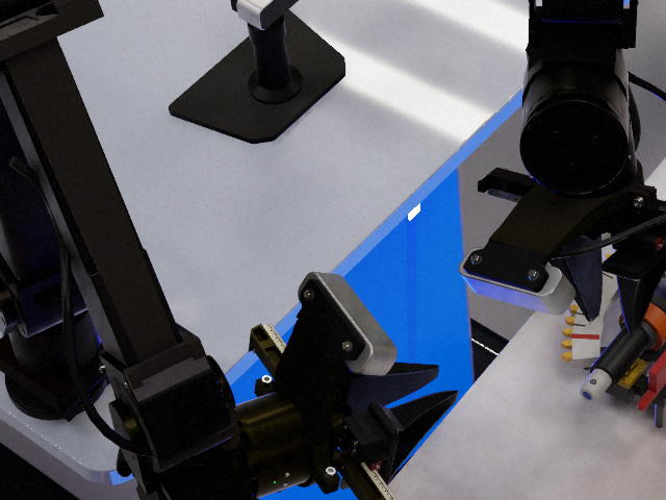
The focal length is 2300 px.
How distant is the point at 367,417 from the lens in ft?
4.50

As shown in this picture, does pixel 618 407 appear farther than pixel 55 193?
Yes

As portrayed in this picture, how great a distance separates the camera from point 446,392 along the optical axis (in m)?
1.42

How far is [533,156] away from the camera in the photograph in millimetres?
1322

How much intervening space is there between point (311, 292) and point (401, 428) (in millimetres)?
103

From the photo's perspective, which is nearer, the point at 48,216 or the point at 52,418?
the point at 48,216

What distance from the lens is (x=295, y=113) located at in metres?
1.75

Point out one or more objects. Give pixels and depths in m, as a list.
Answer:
- black cylinder (622, 350): 1.476 m

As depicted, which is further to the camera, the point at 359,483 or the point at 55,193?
the point at 359,483

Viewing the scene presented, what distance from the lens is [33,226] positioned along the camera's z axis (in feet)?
4.64

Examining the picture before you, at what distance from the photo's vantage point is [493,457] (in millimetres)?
1519

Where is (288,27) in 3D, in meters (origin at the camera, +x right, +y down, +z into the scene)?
(-0.035, -0.174, 1.808)

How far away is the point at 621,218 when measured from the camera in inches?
56.20

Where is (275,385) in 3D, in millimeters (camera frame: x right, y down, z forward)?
(-35, 82, 1383)

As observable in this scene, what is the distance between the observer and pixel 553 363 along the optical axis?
1565 mm

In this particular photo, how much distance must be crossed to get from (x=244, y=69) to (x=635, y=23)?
0.50 metres

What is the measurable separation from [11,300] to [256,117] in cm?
33.8

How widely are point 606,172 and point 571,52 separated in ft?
0.24
